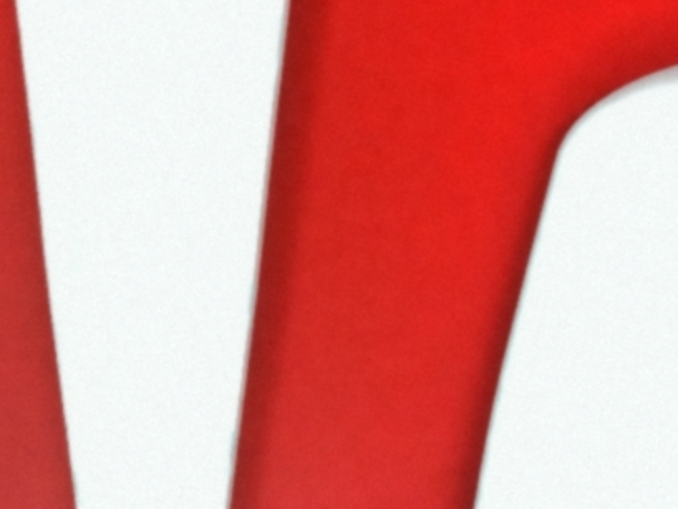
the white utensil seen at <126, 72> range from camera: 13.5 centimetres.
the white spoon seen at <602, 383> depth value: 14.7 centimetres.
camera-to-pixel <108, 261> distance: 14.3 centimetres.
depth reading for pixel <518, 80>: 14.2 centimetres.
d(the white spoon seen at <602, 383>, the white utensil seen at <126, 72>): 4.5 centimetres.
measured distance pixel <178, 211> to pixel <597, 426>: 3.8 centimetres.
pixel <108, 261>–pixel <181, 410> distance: 1.5 centimetres.
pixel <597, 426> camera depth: 14.8 centimetres.
